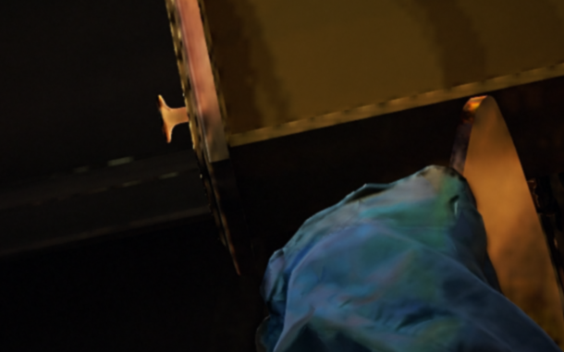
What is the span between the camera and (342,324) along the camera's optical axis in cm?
94.2

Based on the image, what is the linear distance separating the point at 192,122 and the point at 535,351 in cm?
30.5

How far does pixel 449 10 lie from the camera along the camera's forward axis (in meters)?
1.321

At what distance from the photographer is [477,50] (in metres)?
1.302

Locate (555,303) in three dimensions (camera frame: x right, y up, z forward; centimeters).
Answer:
(17.4, -8.1, 121.9)

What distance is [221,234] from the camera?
1238mm

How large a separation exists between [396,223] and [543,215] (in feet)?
2.215

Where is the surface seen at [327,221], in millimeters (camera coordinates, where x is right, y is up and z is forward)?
(24, -24, 1013)

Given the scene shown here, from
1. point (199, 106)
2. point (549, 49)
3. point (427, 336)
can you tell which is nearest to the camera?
point (427, 336)

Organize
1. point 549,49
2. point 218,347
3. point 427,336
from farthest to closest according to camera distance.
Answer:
point 218,347 > point 549,49 > point 427,336

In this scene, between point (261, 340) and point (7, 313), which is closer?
point (261, 340)

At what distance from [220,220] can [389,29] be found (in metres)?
0.200

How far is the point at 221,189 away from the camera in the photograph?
115.9 centimetres

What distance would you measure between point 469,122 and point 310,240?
4.12 inches

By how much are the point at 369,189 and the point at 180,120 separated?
25.8 cm

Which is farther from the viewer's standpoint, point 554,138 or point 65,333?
point 65,333

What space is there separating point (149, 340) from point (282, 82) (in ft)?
2.121

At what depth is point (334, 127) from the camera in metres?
1.154

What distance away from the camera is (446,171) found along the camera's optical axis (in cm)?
98.7

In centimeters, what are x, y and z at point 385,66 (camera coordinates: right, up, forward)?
(7.0, 7.4, 130.3)

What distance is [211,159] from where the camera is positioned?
1132 millimetres

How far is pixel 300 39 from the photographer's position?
132.2cm
